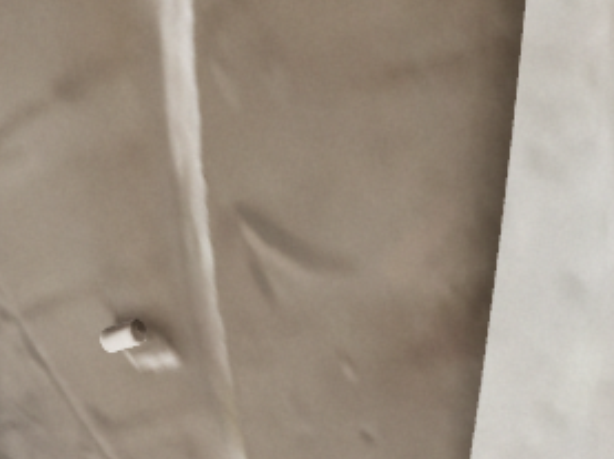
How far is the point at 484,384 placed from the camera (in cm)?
12.3

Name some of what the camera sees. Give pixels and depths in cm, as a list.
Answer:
- white wood strip (575, 260): 10.9 cm

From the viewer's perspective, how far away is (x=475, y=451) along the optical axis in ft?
0.428

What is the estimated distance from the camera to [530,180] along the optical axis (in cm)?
10.5

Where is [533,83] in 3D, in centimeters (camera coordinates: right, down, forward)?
(3.9, -2.7, 9.9)

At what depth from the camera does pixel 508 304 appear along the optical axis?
0.115 meters

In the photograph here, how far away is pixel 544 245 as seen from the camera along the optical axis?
0.109 m

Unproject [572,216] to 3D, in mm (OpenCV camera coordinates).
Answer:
(50, -3, 106)

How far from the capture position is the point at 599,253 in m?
0.107

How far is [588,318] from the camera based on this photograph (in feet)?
0.368

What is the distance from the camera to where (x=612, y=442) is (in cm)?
12.1
